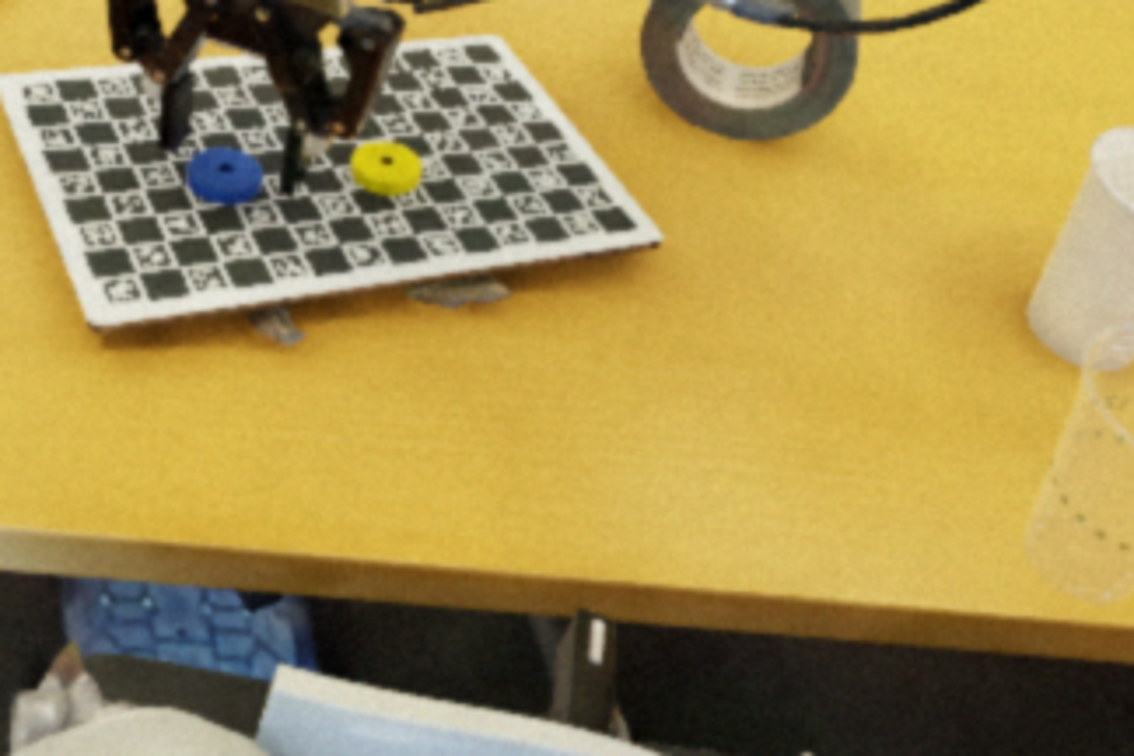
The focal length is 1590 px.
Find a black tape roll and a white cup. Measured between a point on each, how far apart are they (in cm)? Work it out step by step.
Black tape roll: pixel (803, 85), depth ≈ 91.3 cm
White cup: pixel (1121, 222), depth ≈ 79.2 cm
Offset in the image plane ≈ 15.0 cm
Depth offset = 91.3 - 79.2 = 12.1 cm
Distance = √(offset in the image plane² + depth offset²) = √(15.0² + 12.1²) = 19.3 cm
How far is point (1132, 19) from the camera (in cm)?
117.3
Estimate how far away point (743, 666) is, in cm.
189.0
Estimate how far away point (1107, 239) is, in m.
0.802
